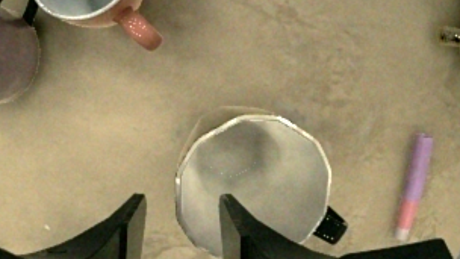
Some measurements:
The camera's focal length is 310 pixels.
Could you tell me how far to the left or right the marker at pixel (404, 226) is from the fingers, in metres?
right 0.235 m
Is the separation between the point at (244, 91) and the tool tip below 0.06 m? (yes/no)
no
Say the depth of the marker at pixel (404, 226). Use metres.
0.262 m
